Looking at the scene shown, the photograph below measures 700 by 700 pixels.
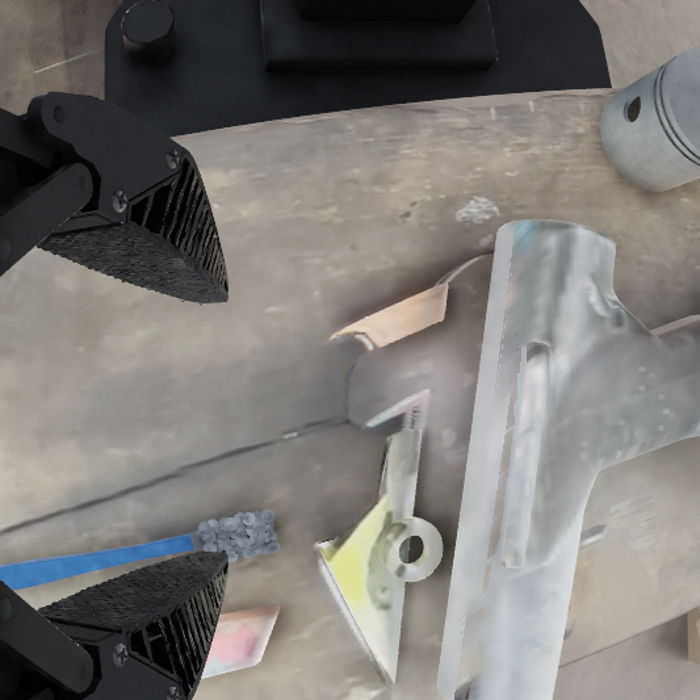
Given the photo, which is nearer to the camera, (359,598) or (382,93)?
(359,598)

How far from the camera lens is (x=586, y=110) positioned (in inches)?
12.36

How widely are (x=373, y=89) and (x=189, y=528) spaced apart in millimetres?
551

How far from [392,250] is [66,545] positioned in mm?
185

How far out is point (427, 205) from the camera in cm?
29.5

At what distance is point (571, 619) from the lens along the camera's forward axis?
0.981 feet

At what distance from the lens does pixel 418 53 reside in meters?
0.667

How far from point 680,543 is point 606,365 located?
0.443 ft

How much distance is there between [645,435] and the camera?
254 millimetres

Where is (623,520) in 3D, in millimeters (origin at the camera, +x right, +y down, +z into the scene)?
(134, 83, 307)

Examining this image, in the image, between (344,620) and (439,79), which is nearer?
(344,620)

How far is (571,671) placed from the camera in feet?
3.323

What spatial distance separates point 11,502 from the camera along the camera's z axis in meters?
0.254

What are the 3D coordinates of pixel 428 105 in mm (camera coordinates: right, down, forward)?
(34, -114, 301)

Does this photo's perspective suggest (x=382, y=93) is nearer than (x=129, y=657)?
No

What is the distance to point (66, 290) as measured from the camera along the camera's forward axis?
0.263 m

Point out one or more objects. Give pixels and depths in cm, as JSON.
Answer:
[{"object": "ring", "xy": [397, 570], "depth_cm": 27.4}, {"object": "peach angular scrap", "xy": [398, 314], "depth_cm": 28.7}]

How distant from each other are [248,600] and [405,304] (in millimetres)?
142
